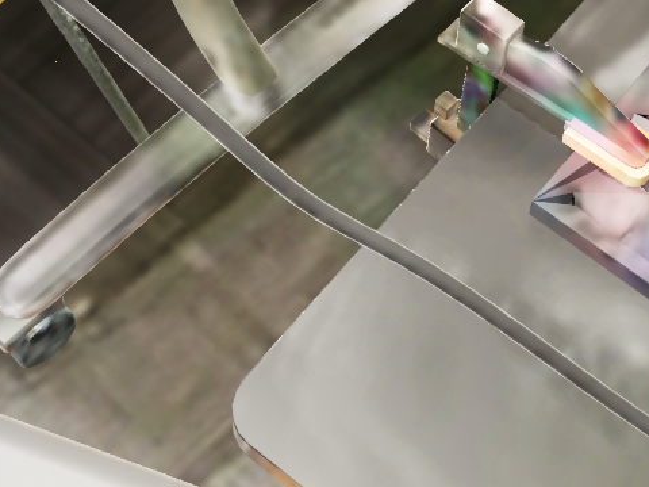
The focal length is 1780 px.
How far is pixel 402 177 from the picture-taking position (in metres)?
1.606

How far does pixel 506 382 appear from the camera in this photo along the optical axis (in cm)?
72.1

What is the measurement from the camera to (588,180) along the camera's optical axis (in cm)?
74.9

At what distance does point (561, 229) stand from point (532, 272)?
0.87 inches

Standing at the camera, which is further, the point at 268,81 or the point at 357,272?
the point at 268,81

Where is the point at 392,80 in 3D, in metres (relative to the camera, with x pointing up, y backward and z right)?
(0.151, -1.648, 0.063)

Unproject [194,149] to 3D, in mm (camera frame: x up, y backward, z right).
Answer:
(78, -1472, -108)

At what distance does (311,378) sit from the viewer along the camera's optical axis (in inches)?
28.39

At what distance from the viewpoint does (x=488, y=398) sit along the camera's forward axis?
2.356 feet

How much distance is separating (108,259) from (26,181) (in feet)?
0.358

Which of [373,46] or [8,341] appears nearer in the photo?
[8,341]

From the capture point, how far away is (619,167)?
2.422ft

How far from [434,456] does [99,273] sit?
2.928 feet

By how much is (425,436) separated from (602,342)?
0.275 feet

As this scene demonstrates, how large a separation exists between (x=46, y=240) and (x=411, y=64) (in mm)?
404

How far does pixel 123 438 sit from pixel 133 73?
1.164 feet

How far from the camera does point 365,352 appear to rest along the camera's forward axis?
72.6cm

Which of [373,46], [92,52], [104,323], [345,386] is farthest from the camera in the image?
[373,46]

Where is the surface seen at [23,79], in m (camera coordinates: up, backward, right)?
(0.152, -1.647, -0.279)

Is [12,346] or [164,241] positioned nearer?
[12,346]

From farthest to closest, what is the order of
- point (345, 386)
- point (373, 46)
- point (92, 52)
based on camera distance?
1. point (373, 46)
2. point (92, 52)
3. point (345, 386)

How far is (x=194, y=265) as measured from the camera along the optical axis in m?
1.568

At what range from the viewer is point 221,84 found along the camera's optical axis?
1.497 m
